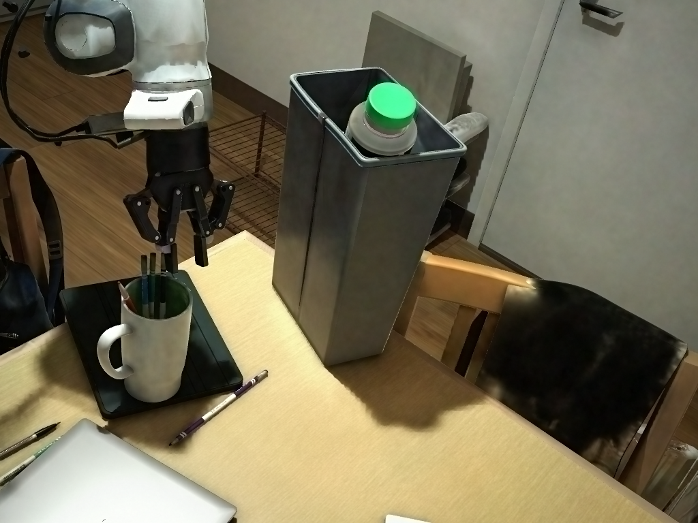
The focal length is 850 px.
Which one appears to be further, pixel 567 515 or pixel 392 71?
pixel 392 71

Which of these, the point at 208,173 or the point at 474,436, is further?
the point at 474,436

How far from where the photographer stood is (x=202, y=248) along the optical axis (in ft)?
3.398

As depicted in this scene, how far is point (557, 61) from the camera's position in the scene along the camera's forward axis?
8.043 feet

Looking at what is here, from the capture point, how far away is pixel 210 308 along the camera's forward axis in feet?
4.190

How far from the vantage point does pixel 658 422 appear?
4.151ft

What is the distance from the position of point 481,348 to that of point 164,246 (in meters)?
0.584

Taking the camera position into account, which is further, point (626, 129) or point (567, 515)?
point (626, 129)

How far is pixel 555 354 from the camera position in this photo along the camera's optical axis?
1305 millimetres

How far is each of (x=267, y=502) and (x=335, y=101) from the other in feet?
1.787

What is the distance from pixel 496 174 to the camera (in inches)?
107.54

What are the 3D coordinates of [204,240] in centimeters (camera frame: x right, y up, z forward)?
(-17.5, 2.6, 103.5)

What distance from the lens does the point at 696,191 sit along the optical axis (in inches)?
92.27

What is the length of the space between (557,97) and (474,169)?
15.77 inches

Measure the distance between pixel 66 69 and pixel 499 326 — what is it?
0.728 meters

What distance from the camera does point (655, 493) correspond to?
1.964 meters

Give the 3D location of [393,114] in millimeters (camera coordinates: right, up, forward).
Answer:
(51, 168, 973)
